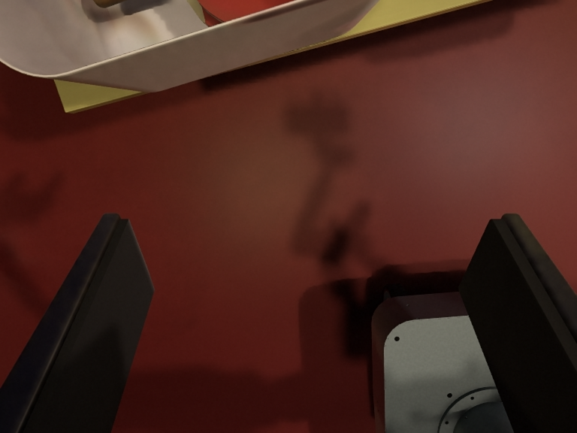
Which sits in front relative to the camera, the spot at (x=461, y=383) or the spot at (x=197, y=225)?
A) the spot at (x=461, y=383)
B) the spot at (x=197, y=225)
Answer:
A
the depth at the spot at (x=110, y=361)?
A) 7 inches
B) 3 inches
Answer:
B
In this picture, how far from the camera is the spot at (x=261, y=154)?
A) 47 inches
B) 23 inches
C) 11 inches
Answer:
A
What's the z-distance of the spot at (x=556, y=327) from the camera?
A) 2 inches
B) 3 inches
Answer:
B
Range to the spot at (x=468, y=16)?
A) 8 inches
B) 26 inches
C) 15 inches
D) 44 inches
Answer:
D
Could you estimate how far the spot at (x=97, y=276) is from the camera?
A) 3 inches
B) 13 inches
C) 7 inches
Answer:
A
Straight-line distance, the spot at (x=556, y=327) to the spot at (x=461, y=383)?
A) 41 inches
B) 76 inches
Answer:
A
